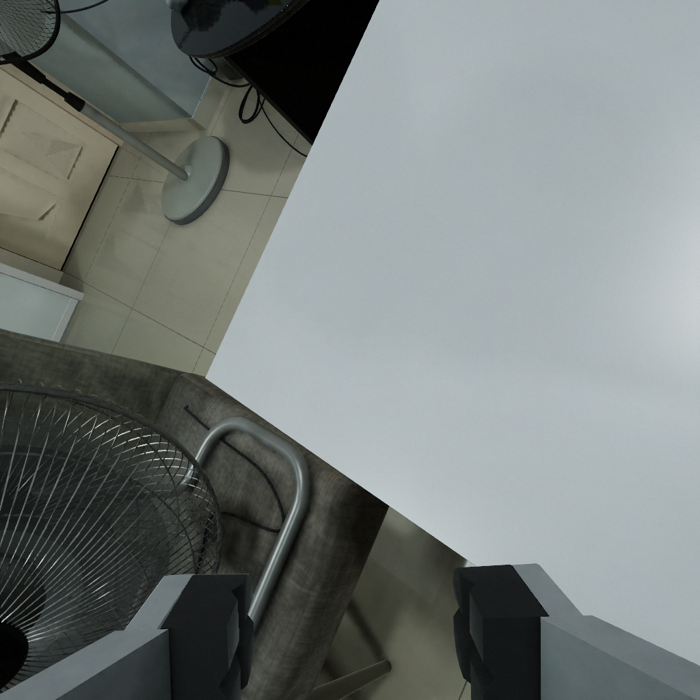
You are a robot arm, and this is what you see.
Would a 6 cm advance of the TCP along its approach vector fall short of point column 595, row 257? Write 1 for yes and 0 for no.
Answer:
1
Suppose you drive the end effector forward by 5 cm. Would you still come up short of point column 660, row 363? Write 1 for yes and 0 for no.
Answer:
1
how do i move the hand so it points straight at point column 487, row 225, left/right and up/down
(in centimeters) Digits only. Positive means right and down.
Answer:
7.4, -10.5
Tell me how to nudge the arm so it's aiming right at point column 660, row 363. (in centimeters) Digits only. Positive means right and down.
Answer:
12.2, -3.8
